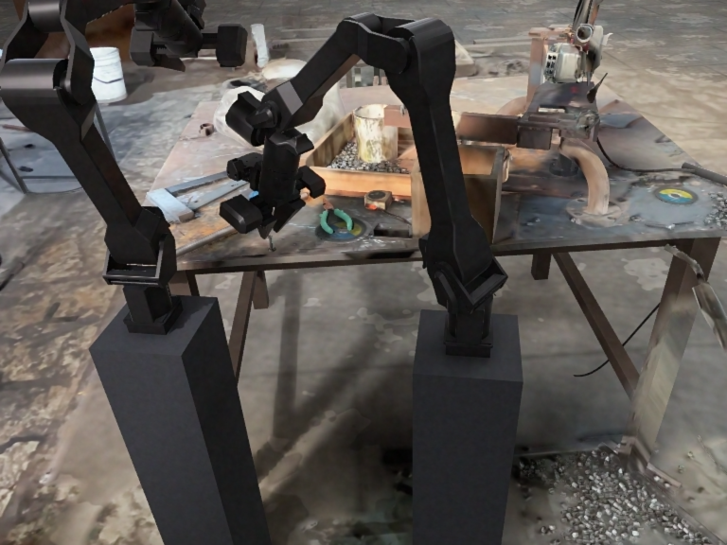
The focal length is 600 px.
Q1. Taking depth into account, what's the distance between point (585, 131) and the cutting disc located at (663, 196)?
A1. approximately 27 cm

Q2. What's the camera depth reading for the grey metal rod located at (227, 230)?
A2. approximately 109 cm

Q3. How much distance separates the camera from point (585, 131)?
A3. approximately 100 cm

